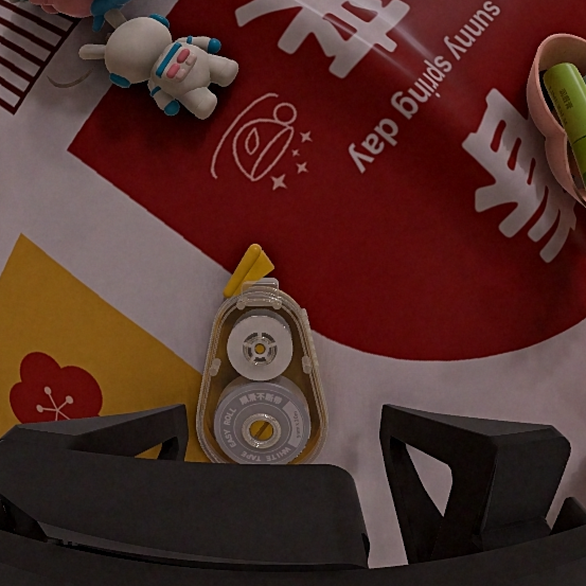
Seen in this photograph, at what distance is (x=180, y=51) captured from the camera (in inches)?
4.34

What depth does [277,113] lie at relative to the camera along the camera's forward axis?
0.429ft

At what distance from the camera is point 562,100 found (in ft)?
0.37

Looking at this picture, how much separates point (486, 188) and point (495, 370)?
74 millimetres

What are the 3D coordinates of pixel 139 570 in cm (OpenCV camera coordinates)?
(-1.9, 3.3, 3.7)

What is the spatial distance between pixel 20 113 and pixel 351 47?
0.13 m

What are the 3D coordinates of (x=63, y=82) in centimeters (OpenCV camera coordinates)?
(-9.0, -8.5, 12.5)

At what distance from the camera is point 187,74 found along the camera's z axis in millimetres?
114

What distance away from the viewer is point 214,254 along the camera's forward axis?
0.459 ft

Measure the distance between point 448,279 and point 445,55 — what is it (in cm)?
8.6

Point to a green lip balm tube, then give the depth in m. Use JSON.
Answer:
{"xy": [556, 82], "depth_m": 0.112}

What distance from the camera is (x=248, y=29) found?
119mm

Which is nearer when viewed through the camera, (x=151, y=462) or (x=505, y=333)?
(x=151, y=462)

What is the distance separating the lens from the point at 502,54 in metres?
0.12

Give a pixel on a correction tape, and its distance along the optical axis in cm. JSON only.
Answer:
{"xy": [282, 410], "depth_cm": 13.5}

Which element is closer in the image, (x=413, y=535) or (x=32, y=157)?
(x=413, y=535)

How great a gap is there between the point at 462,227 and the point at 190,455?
0.465 feet

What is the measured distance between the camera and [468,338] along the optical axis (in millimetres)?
148
